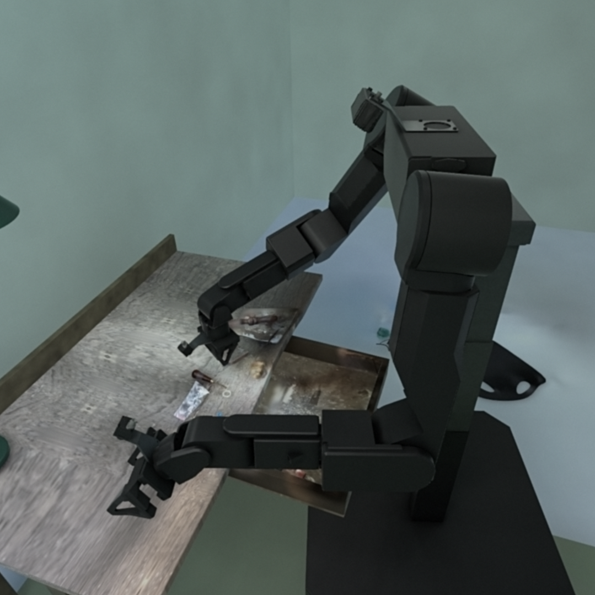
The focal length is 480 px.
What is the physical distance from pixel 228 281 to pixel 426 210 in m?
0.663

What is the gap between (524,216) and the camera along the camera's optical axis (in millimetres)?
724

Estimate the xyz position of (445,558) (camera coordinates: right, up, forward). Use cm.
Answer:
(35.1, -62.2, 112.5)

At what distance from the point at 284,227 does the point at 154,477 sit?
2.094 feet

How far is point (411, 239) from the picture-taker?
0.553 meters

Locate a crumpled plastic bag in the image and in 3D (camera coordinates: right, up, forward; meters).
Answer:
[192, 398], at (-0.262, -0.254, 1.191)

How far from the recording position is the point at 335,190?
1.054 meters

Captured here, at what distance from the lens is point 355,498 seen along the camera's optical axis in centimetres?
125.7

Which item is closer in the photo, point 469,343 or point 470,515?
point 469,343

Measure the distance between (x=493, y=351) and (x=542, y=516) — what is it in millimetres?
952

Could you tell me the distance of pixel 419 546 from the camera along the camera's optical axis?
1.150 metres

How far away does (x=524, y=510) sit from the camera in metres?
1.220

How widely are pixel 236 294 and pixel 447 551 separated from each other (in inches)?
31.38

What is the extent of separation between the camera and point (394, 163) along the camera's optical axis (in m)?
0.735

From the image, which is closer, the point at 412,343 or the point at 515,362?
the point at 412,343

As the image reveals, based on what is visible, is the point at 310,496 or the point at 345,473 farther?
the point at 310,496

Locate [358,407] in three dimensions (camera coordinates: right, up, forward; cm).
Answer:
(16.8, -30.2, 130.3)

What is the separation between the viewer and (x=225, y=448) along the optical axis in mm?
725
